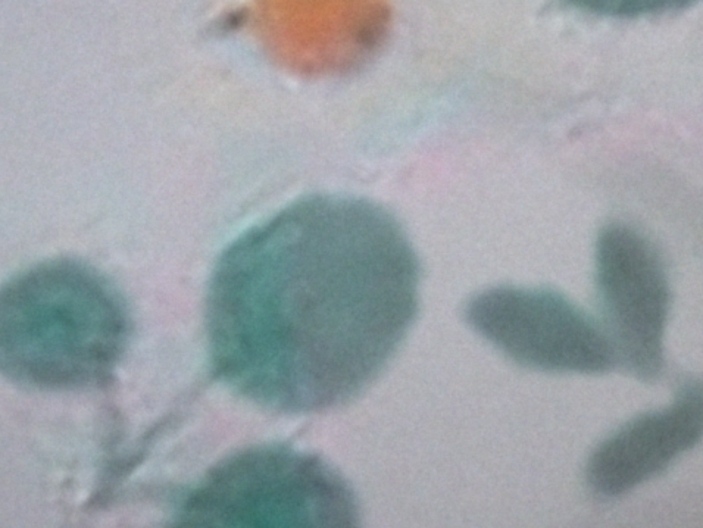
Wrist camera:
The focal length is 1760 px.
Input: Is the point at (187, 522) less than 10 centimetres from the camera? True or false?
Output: False
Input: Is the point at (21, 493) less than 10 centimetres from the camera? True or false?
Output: False
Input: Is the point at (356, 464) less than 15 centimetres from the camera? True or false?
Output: False
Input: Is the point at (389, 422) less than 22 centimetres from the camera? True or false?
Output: False
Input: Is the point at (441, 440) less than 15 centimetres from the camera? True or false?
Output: False
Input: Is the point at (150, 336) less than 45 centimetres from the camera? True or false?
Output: True
